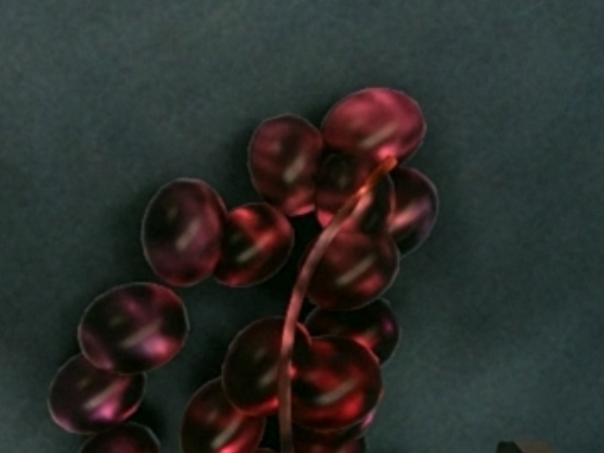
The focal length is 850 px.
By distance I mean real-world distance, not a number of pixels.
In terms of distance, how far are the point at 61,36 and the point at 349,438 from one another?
0.335ft

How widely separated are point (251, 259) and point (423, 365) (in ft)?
0.163

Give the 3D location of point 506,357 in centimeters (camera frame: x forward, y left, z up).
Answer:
(19.5, -4.4, -2.8)

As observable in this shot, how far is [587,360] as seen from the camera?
7.76 inches

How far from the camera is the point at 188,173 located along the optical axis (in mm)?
183

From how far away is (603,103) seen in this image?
188 mm

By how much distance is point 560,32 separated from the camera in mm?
185

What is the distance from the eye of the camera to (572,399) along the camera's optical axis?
0.651ft

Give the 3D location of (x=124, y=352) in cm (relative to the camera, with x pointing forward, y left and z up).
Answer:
(16.7, 3.5, -2.4)

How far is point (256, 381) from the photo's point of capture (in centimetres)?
16.2

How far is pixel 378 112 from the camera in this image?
0.167 metres

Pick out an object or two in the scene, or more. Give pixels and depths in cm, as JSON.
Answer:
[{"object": "dark red grapes", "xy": [354, 338], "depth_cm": 17.3}]

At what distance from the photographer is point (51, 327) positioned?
18.6 centimetres
